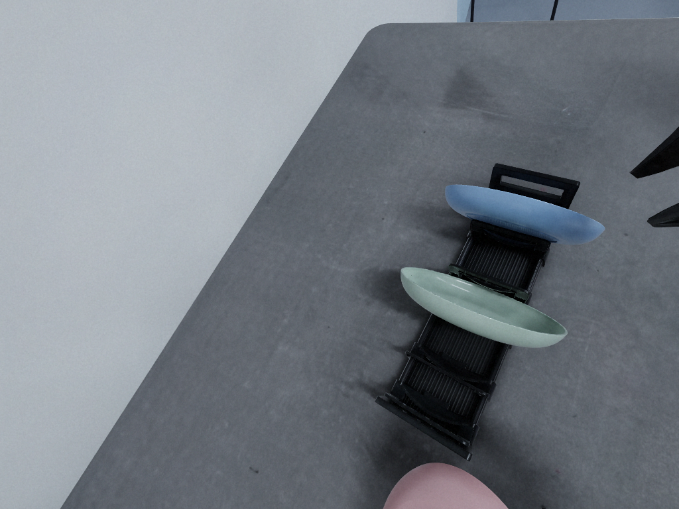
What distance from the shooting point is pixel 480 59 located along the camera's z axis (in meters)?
0.753

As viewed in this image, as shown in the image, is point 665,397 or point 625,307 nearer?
point 665,397

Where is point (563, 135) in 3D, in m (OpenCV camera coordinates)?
(0.402, -0.214, 0.603)

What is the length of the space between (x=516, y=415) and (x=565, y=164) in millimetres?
420

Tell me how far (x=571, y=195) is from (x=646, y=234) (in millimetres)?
125

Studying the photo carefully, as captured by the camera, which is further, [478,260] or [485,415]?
[478,260]

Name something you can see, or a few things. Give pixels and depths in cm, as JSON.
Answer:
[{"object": "blue plate", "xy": [489, 211], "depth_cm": 39.6}, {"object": "green plate", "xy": [515, 318], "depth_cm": 45.3}, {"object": "black dish rack", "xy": [437, 369], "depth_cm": 40.9}]

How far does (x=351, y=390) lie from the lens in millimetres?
499

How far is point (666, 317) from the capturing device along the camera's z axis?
43.3cm

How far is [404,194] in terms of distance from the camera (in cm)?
63.9

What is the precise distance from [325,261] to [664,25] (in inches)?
31.57

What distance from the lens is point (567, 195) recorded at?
1.605 ft

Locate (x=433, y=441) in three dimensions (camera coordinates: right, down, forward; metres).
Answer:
(0.124, 0.246, 0.441)

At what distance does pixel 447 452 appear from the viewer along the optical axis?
0.431 m

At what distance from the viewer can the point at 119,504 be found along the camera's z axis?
1.697 ft

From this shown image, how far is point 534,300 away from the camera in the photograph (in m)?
0.487

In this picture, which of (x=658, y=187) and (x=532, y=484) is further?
(x=658, y=187)

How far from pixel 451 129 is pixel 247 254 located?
19.09 inches
